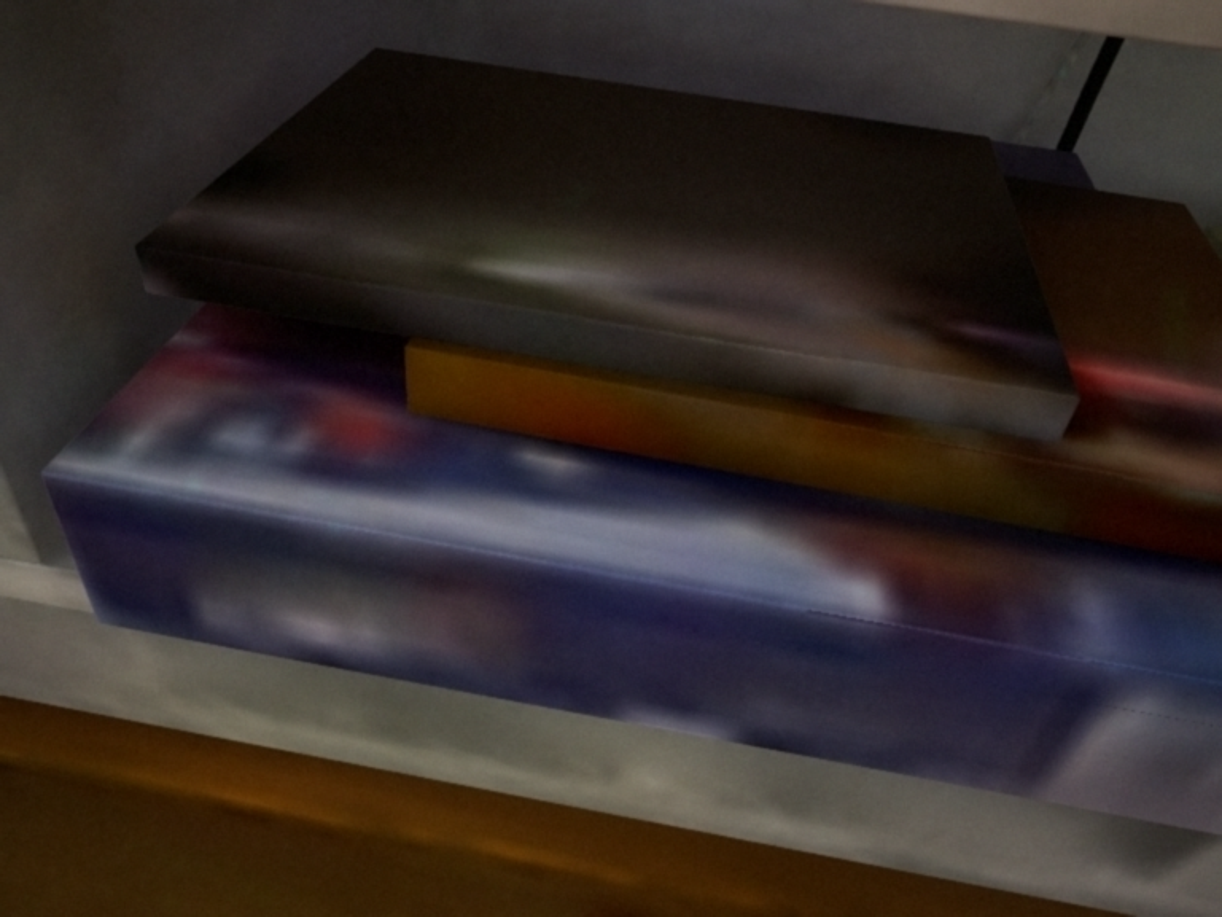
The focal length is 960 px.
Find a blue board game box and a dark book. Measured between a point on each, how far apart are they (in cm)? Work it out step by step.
Blue board game box: at (384, 616), depth ≈ 20.1 cm
Dark book: at (677, 258), depth ≈ 21.8 cm
Offset across the image ≈ 10.0 cm
Depth offset = 21.8 - 20.1 = 1.7 cm
Straight-line distance = √(offset across the image² + depth offset²) = √(10.0² + 1.7²) = 10.1 cm
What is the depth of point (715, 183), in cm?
25.1
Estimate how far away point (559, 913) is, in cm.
33.8
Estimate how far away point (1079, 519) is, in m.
0.199
